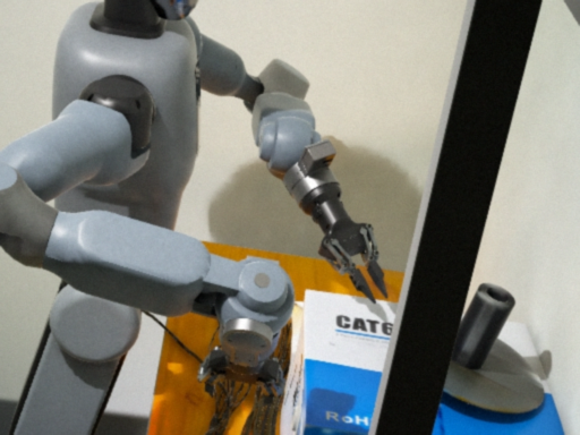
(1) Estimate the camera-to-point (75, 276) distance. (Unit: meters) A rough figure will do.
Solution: 1.5
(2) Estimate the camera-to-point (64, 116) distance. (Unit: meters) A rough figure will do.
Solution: 1.7
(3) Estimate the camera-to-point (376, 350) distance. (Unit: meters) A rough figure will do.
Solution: 1.9
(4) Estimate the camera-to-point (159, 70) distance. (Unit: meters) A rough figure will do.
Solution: 1.8
